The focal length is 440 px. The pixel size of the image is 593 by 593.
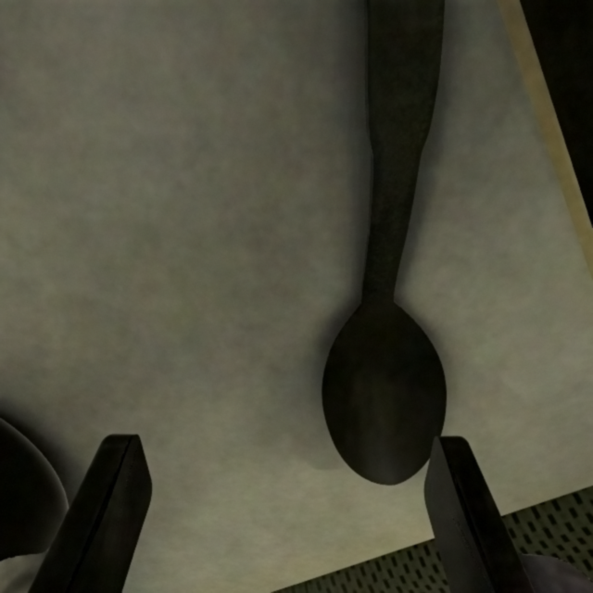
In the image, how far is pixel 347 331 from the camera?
23.0 centimetres

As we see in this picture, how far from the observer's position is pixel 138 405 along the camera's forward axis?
270 mm

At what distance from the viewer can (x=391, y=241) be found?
19.3 cm

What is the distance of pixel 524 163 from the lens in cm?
19.3

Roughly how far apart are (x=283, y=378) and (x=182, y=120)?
148mm

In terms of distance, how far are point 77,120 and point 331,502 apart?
28.9cm

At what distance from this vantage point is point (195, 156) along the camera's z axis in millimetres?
191

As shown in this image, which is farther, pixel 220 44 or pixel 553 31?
pixel 553 31

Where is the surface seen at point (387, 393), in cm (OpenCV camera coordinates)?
(5.1, 5.4, 24.8)

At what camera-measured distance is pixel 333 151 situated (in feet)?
0.623

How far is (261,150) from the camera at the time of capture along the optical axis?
7.47 inches

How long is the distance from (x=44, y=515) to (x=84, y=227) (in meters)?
0.182

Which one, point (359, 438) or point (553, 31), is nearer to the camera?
point (359, 438)

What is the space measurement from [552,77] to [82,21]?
609mm

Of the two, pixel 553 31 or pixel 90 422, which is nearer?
pixel 90 422

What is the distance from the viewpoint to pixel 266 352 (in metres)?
0.249

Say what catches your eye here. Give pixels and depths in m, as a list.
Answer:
- dark grey spoon [397, 420]: 0.248 m

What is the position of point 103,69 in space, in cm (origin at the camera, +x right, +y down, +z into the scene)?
(-7.6, -8.9, 17.3)
